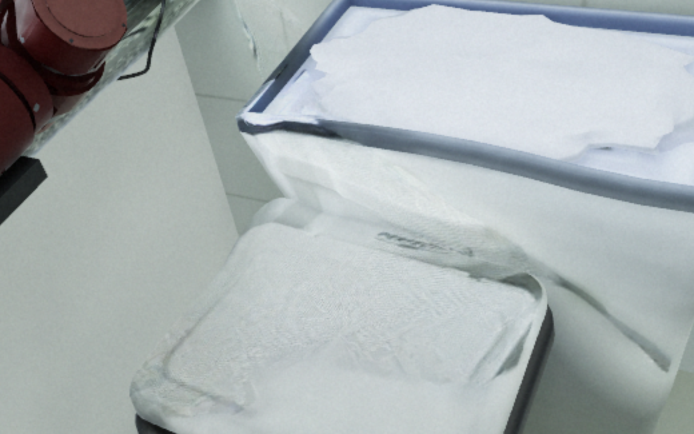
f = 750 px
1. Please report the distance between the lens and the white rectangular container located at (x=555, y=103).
approximately 99.9 cm
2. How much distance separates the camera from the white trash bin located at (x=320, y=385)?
approximately 92.3 cm
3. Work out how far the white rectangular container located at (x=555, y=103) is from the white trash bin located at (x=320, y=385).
approximately 47.1 cm
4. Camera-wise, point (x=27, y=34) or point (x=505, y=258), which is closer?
point (x=27, y=34)
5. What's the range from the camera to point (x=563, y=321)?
approximately 109.3 cm
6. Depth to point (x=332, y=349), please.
approximately 96.1 cm
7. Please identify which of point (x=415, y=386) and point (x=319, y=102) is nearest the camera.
point (x=415, y=386)
